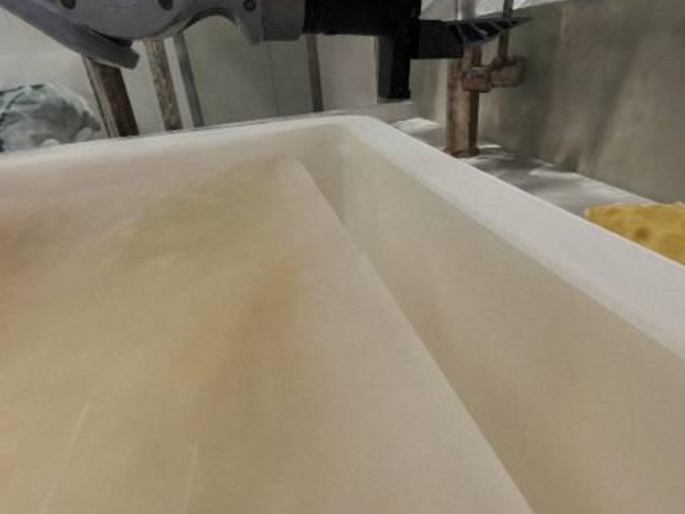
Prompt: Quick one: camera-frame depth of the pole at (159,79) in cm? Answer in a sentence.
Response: It's roughly 60 centimetres from the lens.

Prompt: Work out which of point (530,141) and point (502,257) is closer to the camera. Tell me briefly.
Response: Should be point (502,257).

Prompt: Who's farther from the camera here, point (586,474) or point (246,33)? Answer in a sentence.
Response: Point (246,33) is deeper.

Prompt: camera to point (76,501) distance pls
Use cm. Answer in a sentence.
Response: The camera is 6 centimetres from point (76,501).

